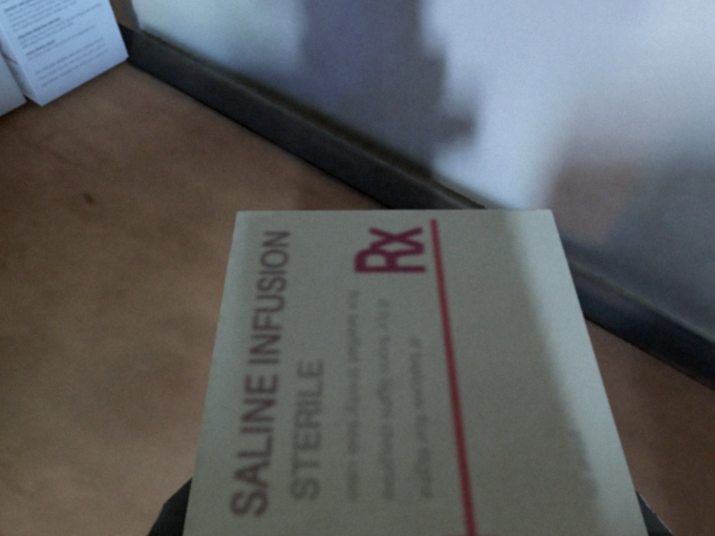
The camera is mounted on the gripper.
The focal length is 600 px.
(1) Quick one: depth of the spot at pixel (616,473)?
Solution: It's about 85 millimetres away.
(2) Quick one: depth of the spot at pixel (520,457)?
Solution: It's about 86 millimetres away.
(3) Quick one: depth of the spot at pixel (147,199)?
Solution: It's about 296 millimetres away.
(4) Quick one: depth of the spot at pixel (138,439)?
Solution: It's about 219 millimetres away.
(5) Quick one: depth of the spot at pixel (173,239)?
Solution: It's about 279 millimetres away.
(6) Quick one: depth of the spot at pixel (239,395)?
Solution: It's about 93 millimetres away.
(7) Give the depth of the spot at pixel (49,392) relative to the camera.
Solution: Depth: 232 millimetres.
(8) The spot at pixel (49,392) to the spot at pixel (173,239), how far?
Solution: About 84 millimetres apart.
